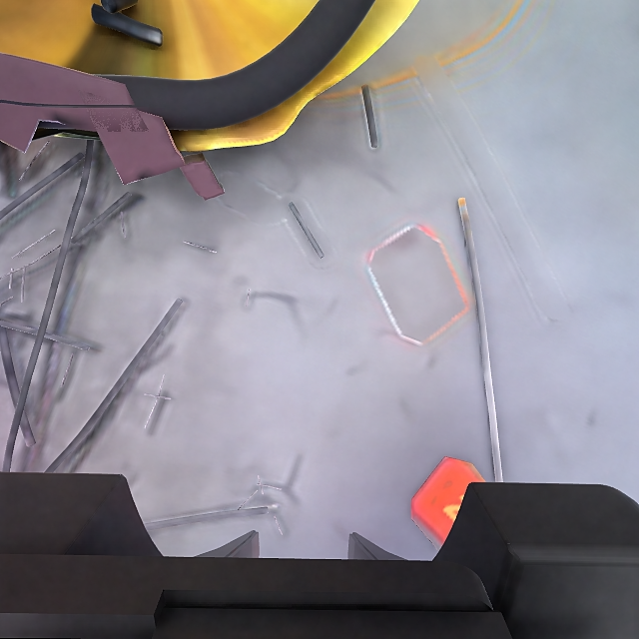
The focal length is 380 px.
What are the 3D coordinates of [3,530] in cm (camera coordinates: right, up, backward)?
(-3.2, -2.1, -3.8)

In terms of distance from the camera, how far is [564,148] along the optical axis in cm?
29.3

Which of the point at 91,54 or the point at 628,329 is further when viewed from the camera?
the point at 628,329

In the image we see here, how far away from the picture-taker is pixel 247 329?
230 mm

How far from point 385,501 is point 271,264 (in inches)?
6.77

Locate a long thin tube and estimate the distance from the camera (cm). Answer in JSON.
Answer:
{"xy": [481, 327], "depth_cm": 26.7}

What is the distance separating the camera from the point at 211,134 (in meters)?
0.18

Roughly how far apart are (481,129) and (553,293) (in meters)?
0.13

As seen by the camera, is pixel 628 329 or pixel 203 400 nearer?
pixel 203 400

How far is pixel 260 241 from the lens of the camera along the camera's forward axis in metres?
0.23

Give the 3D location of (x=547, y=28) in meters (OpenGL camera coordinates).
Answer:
(0.175, 0.223, -0.291)

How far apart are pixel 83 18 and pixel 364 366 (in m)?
0.25

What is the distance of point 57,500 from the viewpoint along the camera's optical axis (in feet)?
0.14

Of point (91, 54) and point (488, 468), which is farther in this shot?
point (488, 468)

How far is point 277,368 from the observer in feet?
0.77

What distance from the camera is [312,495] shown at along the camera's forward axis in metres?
0.24

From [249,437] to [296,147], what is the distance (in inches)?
7.20

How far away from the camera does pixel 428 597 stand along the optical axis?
0.107 feet
